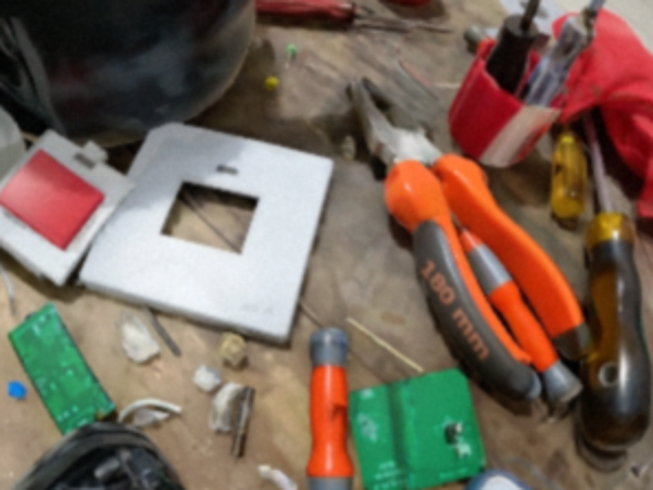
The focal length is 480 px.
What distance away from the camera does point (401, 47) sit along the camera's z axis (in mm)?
280

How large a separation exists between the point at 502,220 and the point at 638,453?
0.437 feet

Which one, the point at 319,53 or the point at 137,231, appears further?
the point at 319,53

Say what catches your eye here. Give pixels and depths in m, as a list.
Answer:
- clear handled screwdriver (577, 29): 0.173 m
- black hollow housing (93, 488): 0.127 m
- orange handled screwdriver (328, 361): 0.170 m
- white switch cover plate (155, 269): 0.183 m

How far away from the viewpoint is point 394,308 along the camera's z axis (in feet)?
0.652

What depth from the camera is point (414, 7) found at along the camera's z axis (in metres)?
0.304

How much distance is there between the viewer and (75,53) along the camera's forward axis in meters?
0.154

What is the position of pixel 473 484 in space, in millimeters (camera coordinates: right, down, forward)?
(55, 90, 159)

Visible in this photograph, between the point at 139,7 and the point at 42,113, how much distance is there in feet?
0.270

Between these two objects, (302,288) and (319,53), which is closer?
(302,288)

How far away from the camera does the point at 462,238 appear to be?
8.21 inches

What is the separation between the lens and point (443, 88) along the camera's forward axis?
26.7 centimetres

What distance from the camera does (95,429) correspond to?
0.128 meters

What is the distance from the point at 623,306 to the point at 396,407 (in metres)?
0.111

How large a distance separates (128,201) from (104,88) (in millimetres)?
50

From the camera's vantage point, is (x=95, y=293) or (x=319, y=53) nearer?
(x=95, y=293)

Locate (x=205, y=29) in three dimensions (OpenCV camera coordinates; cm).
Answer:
(-4.9, -8.8, 17.9)

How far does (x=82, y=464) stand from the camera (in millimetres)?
125
